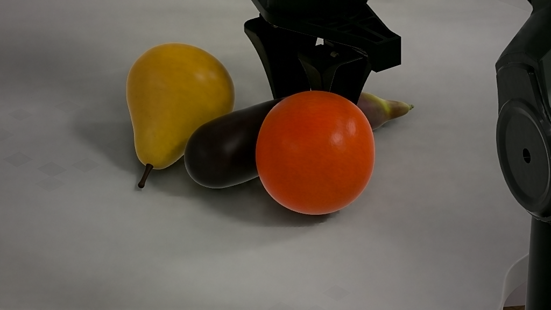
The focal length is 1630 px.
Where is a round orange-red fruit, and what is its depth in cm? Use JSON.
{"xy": [321, 137], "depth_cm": 99.8}
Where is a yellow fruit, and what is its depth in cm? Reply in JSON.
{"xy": [201, 85], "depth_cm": 107.4}
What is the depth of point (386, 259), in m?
0.999
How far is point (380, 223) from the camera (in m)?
1.035
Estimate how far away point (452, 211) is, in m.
1.047
